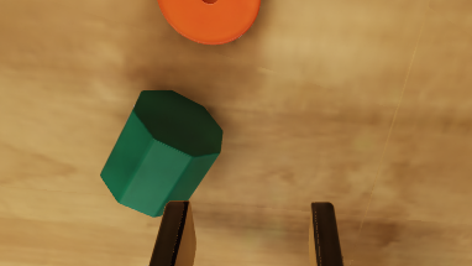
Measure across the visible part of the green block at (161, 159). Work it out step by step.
True span ≈ 5.1 cm
Endpoints: (136, 210), (191, 100)
Apparent span = √((191 − 136)² + (210 − 100)²) = 123 px
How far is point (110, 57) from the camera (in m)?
0.195
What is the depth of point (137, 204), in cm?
19.3
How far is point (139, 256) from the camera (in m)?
0.269
